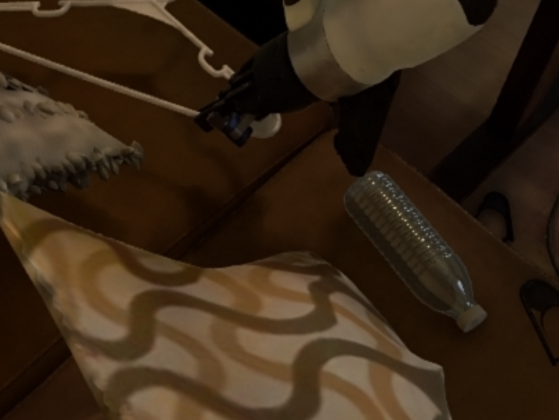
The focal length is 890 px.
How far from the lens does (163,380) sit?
59.7 cm

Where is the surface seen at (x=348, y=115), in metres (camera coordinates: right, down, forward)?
(0.064, -0.088, 0.842)

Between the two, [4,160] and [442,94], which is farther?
[442,94]

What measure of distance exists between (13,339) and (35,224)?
10.76 inches

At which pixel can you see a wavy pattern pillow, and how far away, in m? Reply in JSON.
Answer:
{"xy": [254, 395], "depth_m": 0.621}

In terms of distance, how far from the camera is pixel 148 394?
58.4 centimetres

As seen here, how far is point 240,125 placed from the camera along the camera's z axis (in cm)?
86.7

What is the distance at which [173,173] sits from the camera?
1011 mm

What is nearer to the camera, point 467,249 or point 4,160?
point 4,160

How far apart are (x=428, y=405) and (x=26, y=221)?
0.344m

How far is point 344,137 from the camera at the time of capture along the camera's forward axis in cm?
84.0

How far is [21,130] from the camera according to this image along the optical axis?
0.819 metres

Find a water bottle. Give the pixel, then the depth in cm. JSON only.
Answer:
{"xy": [410, 253], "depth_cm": 93.0}

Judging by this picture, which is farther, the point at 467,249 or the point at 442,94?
the point at 442,94

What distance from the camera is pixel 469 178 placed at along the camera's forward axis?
4.897ft

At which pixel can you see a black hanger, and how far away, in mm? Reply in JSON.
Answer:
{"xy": [541, 289], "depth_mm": 978}

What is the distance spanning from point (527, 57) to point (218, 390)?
978 mm

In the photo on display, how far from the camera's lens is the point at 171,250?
3.188 ft

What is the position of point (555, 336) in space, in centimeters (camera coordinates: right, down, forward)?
(29.0, 13.3, 94.2)

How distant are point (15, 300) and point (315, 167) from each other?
36.9 cm
